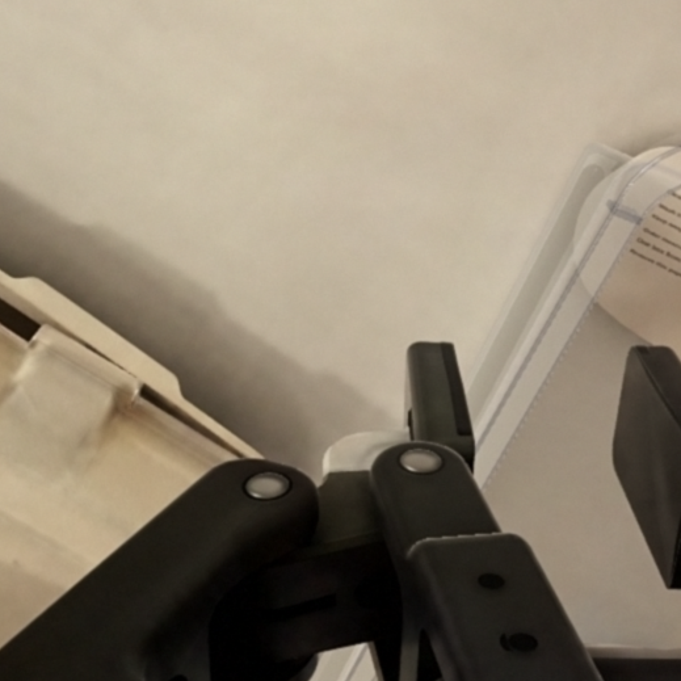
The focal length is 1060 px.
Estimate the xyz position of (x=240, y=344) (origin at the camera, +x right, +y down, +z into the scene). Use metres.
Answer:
(-0.031, 0.002, 0.330)

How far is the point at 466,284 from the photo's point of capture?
0.320 meters

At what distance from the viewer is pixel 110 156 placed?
0.308 meters

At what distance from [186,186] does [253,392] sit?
2.67 inches

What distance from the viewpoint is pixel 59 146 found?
12.10 inches

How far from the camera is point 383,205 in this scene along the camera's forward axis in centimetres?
31.2

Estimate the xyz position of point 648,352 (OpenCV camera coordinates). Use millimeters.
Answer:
(47, 2, 161)

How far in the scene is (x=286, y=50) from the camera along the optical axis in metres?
0.296

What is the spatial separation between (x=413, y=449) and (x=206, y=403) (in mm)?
219

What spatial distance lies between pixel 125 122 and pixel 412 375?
17.9 centimetres

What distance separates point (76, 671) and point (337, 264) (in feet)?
0.776

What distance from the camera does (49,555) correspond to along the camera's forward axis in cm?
27.6

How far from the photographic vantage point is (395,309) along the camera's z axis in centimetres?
32.4

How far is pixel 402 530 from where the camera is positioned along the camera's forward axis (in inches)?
4.33

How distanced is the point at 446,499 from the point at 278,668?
0.029 m

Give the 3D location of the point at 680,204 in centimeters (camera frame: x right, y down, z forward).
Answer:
(9.6, -3.8, 30.1)

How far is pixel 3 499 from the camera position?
0.266 m
